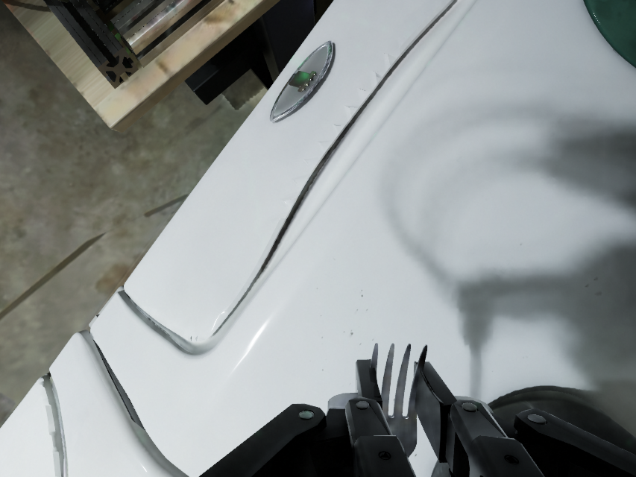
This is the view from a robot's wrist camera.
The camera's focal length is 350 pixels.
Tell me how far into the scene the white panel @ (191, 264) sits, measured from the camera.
approx. 0.343 m

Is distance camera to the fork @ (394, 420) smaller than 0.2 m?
yes

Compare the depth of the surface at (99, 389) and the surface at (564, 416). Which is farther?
the surface at (99, 389)

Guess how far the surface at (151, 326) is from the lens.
approx. 0.349 m

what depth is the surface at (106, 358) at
approx. 0.357 m

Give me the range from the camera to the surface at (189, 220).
approx. 0.362 m

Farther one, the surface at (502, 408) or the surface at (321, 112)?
the surface at (321, 112)

